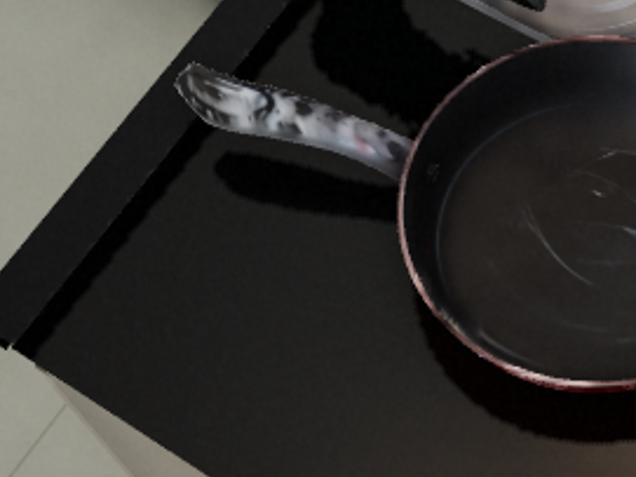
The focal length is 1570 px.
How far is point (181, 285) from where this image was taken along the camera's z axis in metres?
1.100

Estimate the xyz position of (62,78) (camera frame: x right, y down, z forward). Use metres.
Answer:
(-0.366, -0.228, 2.293)

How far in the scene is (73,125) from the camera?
2255 mm

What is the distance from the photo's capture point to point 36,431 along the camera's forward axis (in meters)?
2.055

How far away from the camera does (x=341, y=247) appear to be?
1.094 m

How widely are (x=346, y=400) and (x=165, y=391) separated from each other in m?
0.124

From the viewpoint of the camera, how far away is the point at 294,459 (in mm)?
1031

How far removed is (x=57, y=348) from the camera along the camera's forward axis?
109.3cm

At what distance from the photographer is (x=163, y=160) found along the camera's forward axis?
1128mm

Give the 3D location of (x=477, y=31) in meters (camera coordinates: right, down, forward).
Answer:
(0.117, -0.151, 1.156)

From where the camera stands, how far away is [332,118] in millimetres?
1070

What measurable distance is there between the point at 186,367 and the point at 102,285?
91mm

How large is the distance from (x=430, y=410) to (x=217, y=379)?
0.147m

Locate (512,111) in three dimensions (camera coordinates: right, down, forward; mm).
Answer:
(138, -90, 1111)

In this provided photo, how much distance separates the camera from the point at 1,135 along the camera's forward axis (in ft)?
7.433

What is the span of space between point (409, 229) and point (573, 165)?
0.439ft
